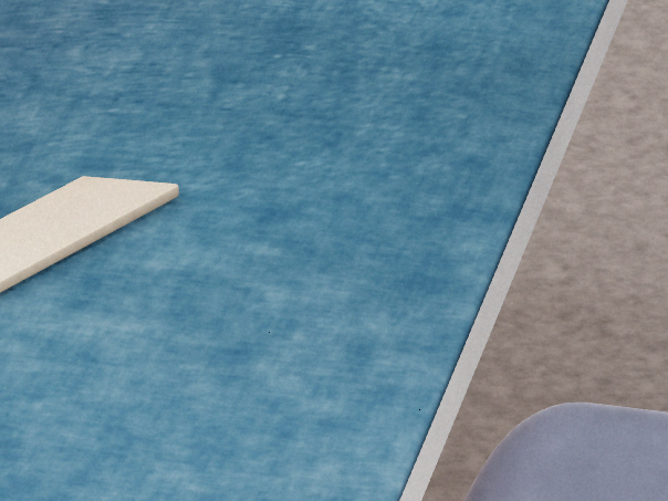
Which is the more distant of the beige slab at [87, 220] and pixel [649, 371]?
pixel [649, 371]
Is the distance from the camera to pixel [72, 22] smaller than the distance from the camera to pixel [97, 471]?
no
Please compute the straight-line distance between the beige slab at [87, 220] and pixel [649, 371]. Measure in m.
about 1.43 meters
